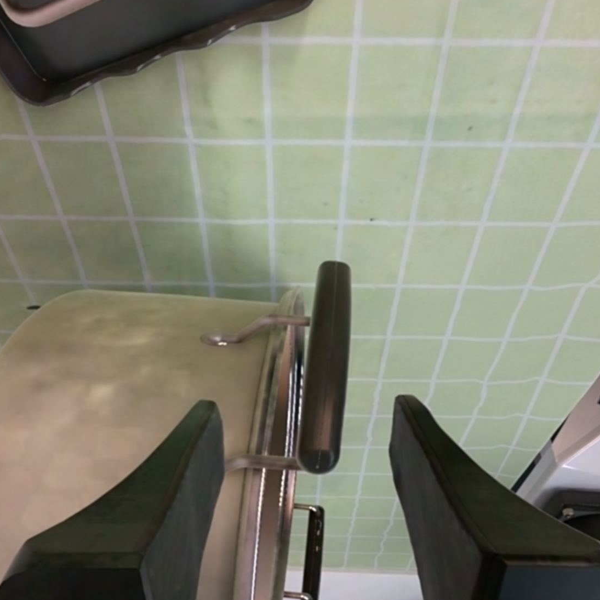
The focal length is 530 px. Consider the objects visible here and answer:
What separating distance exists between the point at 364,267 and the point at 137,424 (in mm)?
172

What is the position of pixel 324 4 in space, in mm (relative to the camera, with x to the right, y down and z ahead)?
(10, -124, 227)

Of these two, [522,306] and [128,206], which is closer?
[128,206]

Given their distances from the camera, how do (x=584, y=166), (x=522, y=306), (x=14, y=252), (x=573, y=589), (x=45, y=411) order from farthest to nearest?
(x=522, y=306) > (x=14, y=252) > (x=584, y=166) > (x=45, y=411) > (x=573, y=589)

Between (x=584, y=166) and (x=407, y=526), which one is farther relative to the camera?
(x=584, y=166)

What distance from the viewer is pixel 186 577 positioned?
0.362 feet

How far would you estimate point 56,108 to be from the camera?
25.8cm

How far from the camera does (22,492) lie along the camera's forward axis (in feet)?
0.64

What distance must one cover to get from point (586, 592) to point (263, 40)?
0.754ft

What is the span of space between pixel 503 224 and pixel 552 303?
7.7 centimetres

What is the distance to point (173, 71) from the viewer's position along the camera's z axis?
0.24 metres

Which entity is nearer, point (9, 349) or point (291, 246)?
point (9, 349)

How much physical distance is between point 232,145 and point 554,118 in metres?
0.16

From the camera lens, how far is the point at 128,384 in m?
0.21

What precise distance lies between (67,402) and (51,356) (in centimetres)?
2.5

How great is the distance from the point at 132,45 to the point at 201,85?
0.03 m

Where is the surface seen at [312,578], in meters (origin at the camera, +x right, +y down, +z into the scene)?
(0.009, 0.204, 0.380)

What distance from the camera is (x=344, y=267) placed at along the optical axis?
19.3cm

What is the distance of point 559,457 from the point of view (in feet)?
1.52

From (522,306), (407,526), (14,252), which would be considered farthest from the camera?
(522,306)

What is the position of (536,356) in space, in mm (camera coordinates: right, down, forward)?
(168, 40, 378)

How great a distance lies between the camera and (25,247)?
316 millimetres

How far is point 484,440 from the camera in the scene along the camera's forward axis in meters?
0.45
